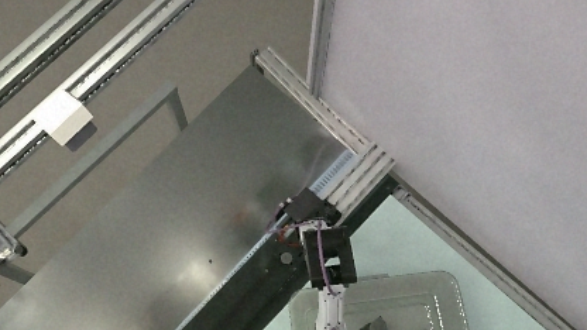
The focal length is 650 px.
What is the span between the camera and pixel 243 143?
1808mm

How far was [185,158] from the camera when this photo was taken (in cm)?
178.7

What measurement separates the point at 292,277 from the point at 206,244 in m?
0.24

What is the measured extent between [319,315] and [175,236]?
51.4cm

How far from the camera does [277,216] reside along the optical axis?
174.1 centimetres

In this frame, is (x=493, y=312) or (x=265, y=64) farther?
(x=265, y=64)

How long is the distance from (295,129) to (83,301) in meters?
0.73

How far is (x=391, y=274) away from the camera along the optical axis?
1.70m

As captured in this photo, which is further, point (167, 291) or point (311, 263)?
point (167, 291)

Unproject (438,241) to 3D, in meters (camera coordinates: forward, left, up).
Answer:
(1.731, -0.380, -0.204)

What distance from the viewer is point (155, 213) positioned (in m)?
1.73

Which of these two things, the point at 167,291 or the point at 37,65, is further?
the point at 167,291

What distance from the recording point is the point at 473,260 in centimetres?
174.7

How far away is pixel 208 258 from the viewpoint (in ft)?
5.57

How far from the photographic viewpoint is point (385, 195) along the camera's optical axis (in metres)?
1.79

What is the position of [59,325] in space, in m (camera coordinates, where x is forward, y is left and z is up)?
(1.629, 0.602, -0.412)

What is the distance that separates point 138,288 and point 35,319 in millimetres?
275

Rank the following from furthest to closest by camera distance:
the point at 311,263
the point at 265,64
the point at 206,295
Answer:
the point at 265,64
the point at 206,295
the point at 311,263

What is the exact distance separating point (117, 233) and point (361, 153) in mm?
699

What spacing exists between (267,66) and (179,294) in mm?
691

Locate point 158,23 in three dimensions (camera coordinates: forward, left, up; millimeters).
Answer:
(823, 171, 178)

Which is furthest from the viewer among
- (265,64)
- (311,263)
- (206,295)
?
(265,64)

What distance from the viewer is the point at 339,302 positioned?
1328mm
